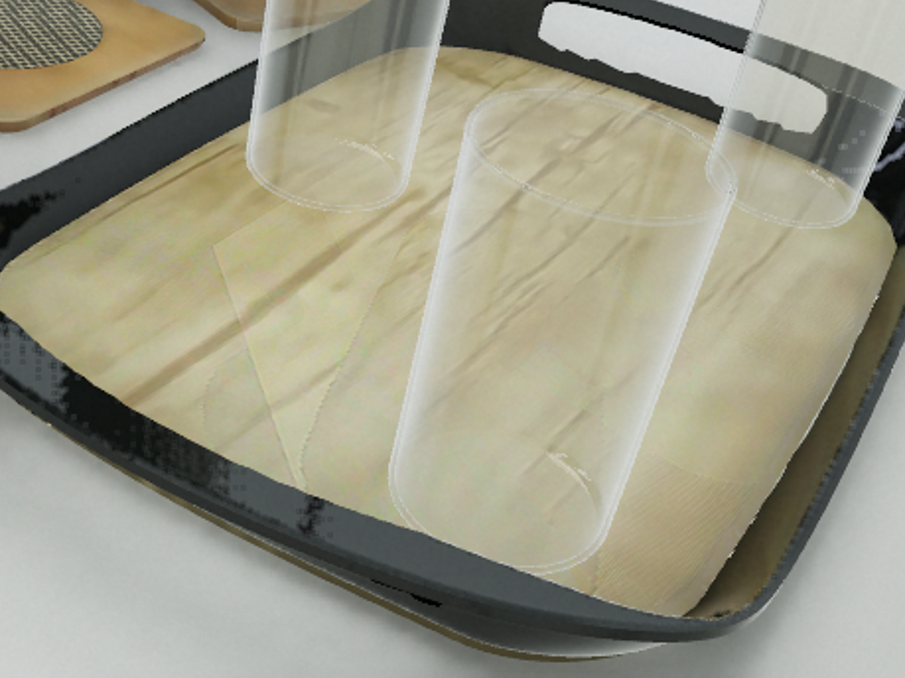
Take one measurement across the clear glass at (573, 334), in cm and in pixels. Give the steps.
Physical span ~ 6.5 cm
Edges: (432, 281), (668, 371)
Span in the image = sqrt((668 - 432)**2 + (371 - 281)**2) = 253 px
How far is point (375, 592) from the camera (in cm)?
38.0
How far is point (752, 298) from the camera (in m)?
0.55
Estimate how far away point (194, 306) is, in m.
0.48
